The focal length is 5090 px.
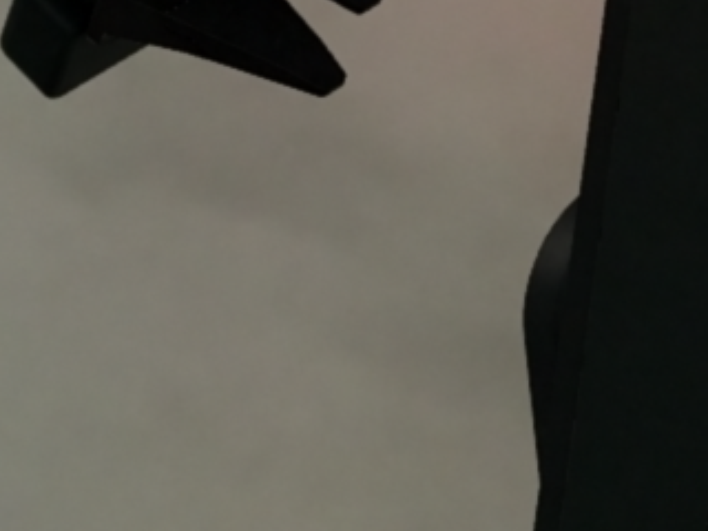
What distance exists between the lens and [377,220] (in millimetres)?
1678

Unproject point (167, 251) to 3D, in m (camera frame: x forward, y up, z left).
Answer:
(1.664, 0.005, 0.061)

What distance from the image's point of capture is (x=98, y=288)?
1.649m

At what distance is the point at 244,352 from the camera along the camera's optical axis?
5.336 ft

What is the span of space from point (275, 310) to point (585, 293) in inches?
26.45

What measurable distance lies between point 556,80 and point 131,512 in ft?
0.845

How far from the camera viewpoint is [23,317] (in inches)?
64.48

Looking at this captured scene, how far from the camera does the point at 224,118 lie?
67.62 inches

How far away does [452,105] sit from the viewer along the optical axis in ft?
5.660

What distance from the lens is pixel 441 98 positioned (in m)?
1.728

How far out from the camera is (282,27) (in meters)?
1.509

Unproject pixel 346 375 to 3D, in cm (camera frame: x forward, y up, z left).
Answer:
(161.9, -3.5, 0.2)

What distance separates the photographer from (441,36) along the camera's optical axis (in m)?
1.754

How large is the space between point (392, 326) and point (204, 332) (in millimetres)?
61

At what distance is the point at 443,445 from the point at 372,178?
13.4cm

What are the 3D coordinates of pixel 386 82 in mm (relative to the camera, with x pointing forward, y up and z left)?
(1734, 62, -11)
